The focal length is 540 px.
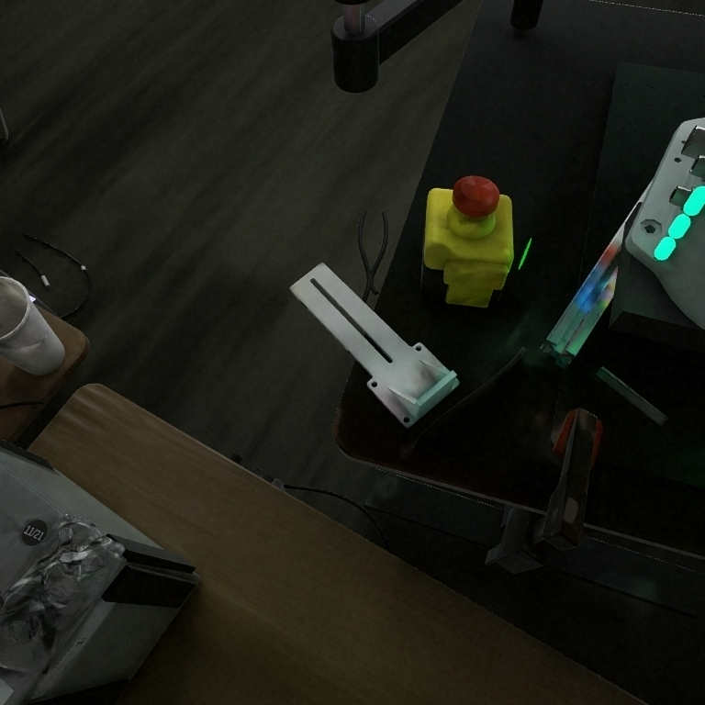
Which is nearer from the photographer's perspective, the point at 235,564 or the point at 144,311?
the point at 235,564

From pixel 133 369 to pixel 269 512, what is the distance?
89.6cm

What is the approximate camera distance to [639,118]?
1.816ft

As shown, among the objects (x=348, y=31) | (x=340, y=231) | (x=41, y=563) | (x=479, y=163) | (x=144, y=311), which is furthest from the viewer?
(x=340, y=231)

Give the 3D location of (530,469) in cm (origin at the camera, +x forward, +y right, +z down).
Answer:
(41.1, 13.6, 9.0)

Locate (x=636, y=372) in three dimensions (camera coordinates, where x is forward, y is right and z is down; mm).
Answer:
(433, 229, 16)

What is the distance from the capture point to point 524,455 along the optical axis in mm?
416

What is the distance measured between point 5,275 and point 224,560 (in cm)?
125.9

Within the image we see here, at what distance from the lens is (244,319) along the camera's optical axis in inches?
55.57

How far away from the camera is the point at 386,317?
1.558ft

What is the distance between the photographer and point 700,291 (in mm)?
379

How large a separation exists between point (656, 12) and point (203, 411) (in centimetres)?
112.4

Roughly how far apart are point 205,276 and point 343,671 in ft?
3.775

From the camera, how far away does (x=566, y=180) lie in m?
0.534

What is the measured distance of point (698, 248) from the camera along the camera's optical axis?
0.368 m

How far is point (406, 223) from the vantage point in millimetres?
519

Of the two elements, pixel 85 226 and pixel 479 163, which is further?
pixel 85 226
